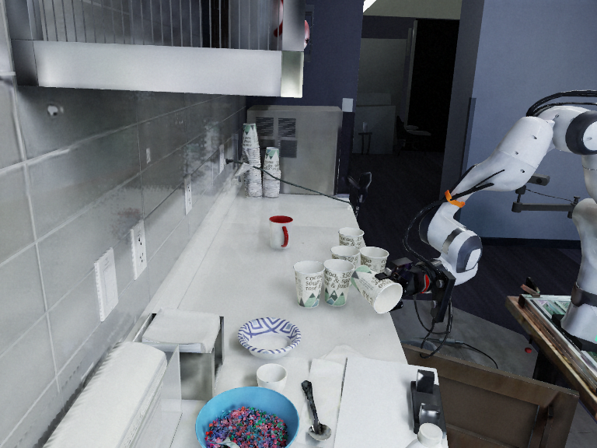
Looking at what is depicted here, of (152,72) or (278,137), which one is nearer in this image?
(152,72)

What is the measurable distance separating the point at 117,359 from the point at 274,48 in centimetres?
51.7

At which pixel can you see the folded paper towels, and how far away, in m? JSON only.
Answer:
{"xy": [105, 428], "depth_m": 0.580}

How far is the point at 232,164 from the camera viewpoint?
7.524ft

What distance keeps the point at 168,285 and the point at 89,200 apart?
0.47 meters

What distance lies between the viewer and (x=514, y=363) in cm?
253.7

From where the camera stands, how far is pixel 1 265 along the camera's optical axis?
1.711 feet

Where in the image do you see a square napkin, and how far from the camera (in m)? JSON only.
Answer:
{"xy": [161, 330], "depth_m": 0.910}

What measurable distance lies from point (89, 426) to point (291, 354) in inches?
21.85

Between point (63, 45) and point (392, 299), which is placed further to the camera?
point (392, 299)

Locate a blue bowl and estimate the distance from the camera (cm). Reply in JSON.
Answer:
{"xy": [256, 399], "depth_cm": 85.2}

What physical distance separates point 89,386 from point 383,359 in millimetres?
653

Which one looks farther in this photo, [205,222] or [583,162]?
[205,222]

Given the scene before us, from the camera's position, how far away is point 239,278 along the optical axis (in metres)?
1.44

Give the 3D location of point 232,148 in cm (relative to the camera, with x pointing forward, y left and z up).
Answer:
(229.7, 33.1, 38.2)

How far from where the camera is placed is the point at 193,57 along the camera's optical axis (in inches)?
20.41

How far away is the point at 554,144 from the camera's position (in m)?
1.14

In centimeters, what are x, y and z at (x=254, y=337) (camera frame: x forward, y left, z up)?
(112.3, 10.8, -27.8)

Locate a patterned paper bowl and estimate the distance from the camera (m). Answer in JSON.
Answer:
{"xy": [281, 341], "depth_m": 1.118}

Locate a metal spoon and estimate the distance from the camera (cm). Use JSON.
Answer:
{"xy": [320, 431], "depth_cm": 83.9}

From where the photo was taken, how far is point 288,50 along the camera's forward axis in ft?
1.69

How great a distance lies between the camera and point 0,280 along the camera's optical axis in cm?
52.0
